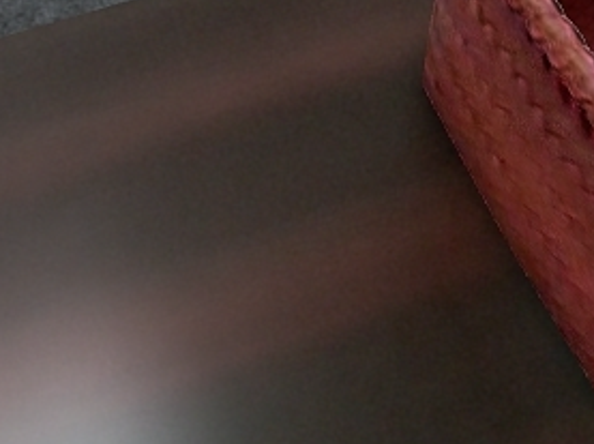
I need to know which is nearer the camera, the point at x=322, y=260 or the point at x=535, y=134.
A. the point at x=535, y=134
B. the point at x=322, y=260
A
I need to know which is nearer the camera, the point at x=562, y=239 or the point at x=357, y=106.
A. the point at x=357, y=106
B. the point at x=562, y=239
B
How far from the point at x=324, y=99 is the point at x=562, y=239?
A. 177 millimetres
B. 111 millimetres
A
Along the viewing direction, how far away is the point at x=324, y=99?
A. 61 millimetres
B. 488 millimetres
C. 121 millimetres
D. 243 millimetres
B
The point at x=140, y=140 is how far from the camera?
A. 867 millimetres
B. 264 millimetres
C. 478 millimetres
D. 1571 millimetres
C
